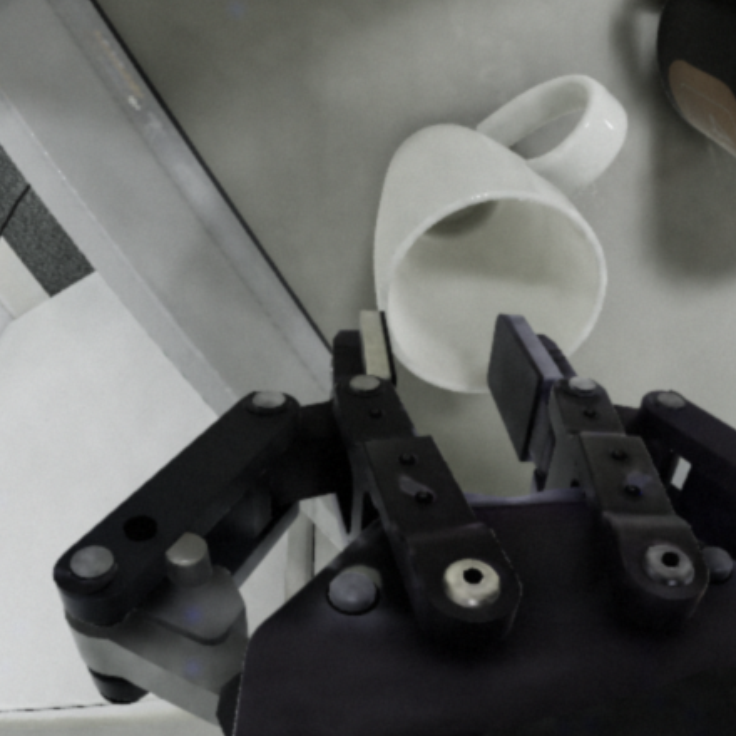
### What's the z-distance of the white mug at <439, 255> from the camera?
Close to 26.0 cm.

### Say the depth of the spot at <681, 0>.
20.4 cm.

### How far apart, point to point, are the white mug at <439, 255> and the spot at <541, 256>?
It comes to 4.8 cm.

### Which object, the spot at <22, 290> or the spot at <109, 211>, has more distance to the camera?
The spot at <22, 290> lies farther out.

### Report the depth value at the spot at <735, 318>.
Maybe 32.2 cm.

